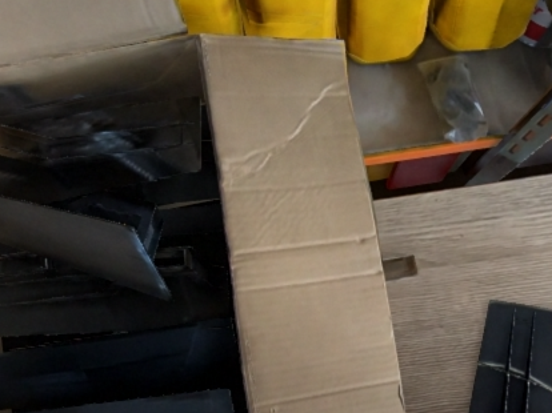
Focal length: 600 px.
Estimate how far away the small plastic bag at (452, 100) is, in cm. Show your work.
Physical span ≈ 5.5 cm
Edge pixels: (436, 106), (476, 93)
Span in pixels = √((476 - 436)² + (106 - 93)²) = 42 px
Distance from the camera = focal length · physical span / span in pixels = 600 · 5.5 / 42 = 78.6 cm
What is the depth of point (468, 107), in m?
0.777
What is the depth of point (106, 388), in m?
0.712
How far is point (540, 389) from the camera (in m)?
0.762
